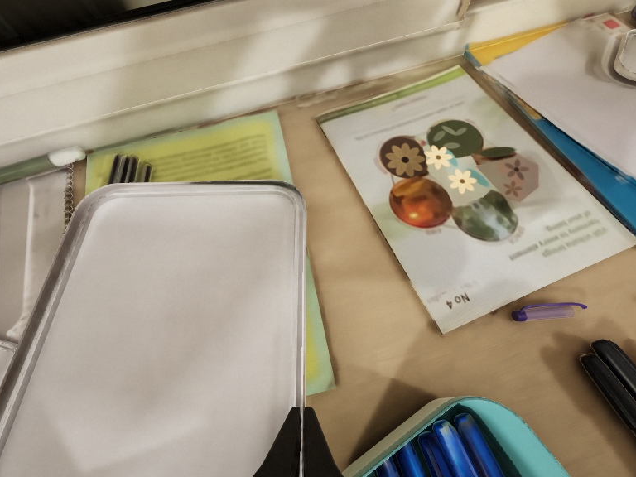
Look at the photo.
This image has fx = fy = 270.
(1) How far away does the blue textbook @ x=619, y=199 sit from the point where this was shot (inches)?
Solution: ~9.4 inches
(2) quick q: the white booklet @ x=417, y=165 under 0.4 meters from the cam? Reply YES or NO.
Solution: YES
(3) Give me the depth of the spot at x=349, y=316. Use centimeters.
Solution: ~21.0 centimeters
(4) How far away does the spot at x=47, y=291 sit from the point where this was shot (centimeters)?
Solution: ~12.5 centimeters
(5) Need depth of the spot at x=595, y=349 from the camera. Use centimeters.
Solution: ~19.0 centimeters
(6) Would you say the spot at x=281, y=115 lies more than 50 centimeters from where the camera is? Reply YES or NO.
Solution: NO
